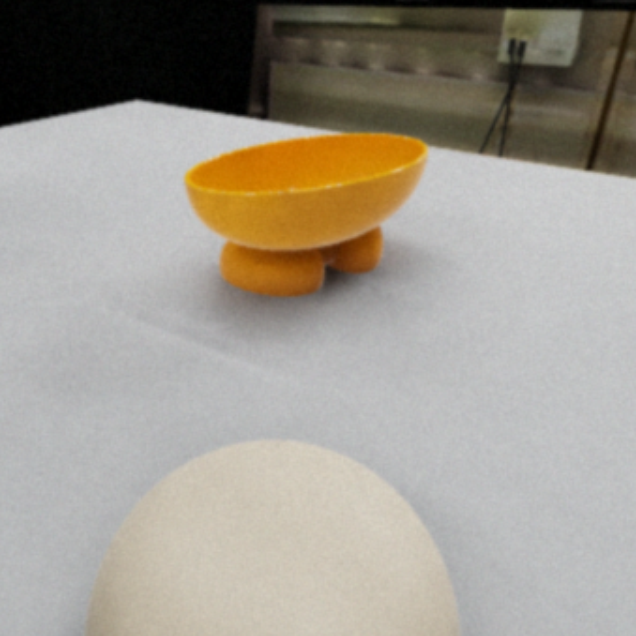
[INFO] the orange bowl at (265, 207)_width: 0.093 meters
